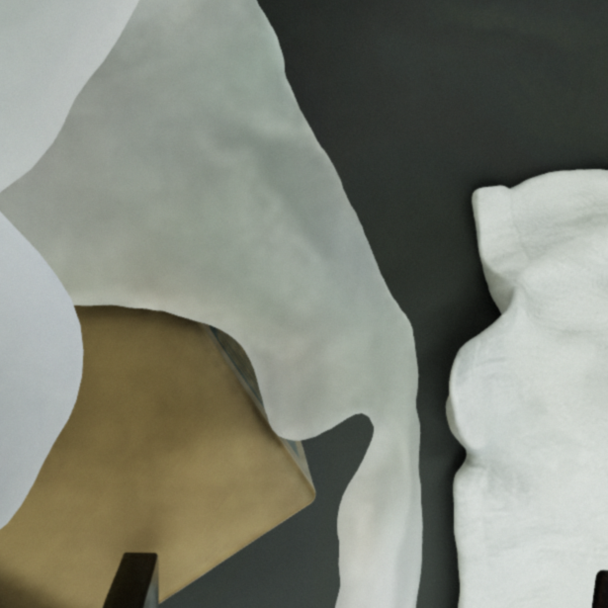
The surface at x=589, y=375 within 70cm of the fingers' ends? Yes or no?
Yes
